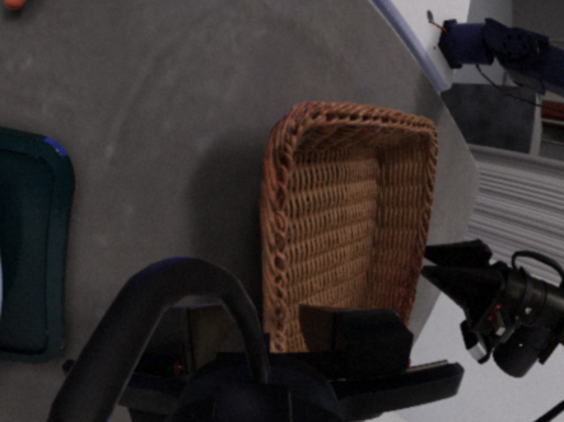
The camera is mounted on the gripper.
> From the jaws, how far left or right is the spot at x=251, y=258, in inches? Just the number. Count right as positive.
-0.5
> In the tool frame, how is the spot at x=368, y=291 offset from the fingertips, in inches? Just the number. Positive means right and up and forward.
(+4.7, -1.6, +5.3)
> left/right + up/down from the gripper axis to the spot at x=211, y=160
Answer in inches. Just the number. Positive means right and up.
(-1.4, +3.9)
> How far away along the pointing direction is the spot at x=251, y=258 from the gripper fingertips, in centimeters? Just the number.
5.7
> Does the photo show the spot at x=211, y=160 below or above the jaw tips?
Above.
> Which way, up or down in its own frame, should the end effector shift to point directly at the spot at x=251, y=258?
up
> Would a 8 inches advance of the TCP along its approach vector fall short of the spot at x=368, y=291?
Nope.
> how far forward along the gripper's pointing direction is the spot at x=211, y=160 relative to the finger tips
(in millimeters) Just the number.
22
